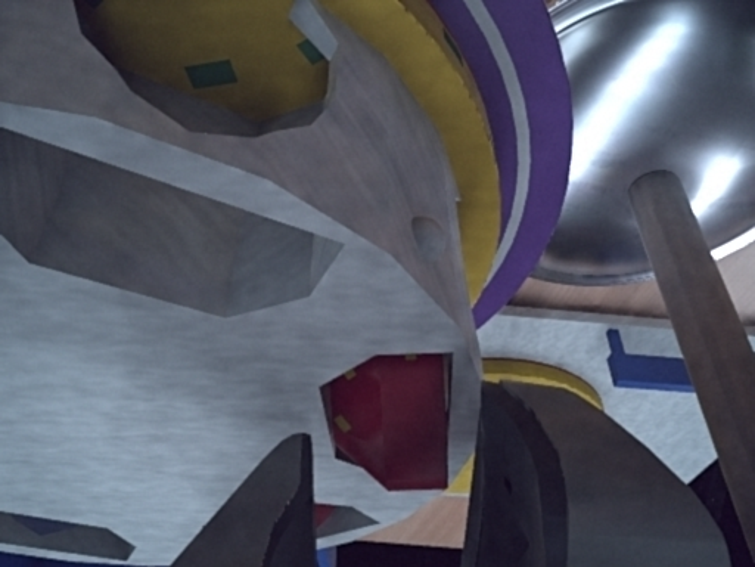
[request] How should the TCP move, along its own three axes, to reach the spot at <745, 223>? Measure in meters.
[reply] right: 0.140 m / down: 0.021 m / forward: 0.152 m
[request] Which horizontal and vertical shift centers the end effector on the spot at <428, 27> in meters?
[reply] right: 0.007 m / up: 0.067 m
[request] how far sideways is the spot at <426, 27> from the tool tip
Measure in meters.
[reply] right: 0.007 m
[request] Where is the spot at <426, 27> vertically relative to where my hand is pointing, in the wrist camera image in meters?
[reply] up: 0.067 m
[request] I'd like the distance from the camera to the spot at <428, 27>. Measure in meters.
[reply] 0.112 m
